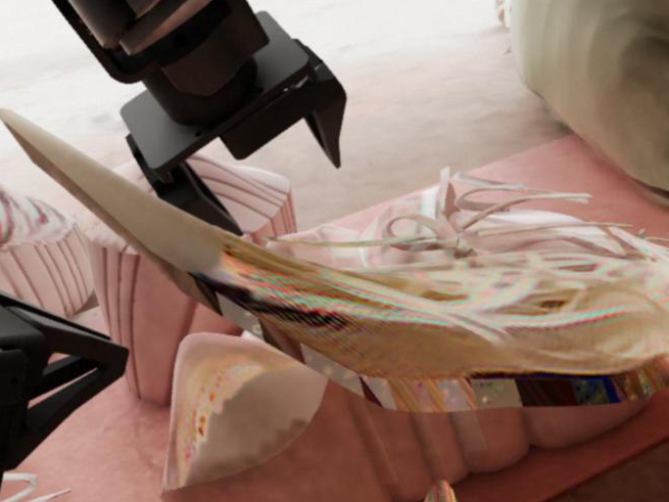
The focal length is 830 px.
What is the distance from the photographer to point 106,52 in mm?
401

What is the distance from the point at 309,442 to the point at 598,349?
16.2 cm

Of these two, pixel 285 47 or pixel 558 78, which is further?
pixel 558 78

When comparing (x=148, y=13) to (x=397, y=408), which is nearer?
(x=148, y=13)

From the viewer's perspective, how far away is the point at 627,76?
2.545 feet

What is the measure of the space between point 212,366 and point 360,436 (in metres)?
0.100

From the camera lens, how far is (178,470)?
465 millimetres

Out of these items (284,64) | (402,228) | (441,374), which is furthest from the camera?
(402,228)

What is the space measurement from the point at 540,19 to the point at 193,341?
0.669m

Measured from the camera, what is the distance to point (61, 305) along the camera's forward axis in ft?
2.796

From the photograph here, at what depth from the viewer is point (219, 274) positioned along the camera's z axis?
0.320 meters

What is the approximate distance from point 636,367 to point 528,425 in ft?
0.455

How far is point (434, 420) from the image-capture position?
0.510m

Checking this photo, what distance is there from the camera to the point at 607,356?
42.3 centimetres

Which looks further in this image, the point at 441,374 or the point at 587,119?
the point at 587,119

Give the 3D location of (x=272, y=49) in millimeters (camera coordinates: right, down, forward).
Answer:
(-34, -110, 452)

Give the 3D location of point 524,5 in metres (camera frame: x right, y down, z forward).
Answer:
(0.235, -0.303, 1.020)

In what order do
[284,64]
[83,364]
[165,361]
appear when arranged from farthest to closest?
[165,361], [284,64], [83,364]

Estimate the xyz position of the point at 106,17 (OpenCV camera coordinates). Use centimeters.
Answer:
(-8.8, -9.0, 32.3)

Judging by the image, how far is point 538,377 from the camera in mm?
387

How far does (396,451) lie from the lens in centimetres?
50.9

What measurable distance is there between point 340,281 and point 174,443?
164mm

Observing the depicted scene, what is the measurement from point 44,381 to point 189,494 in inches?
4.76
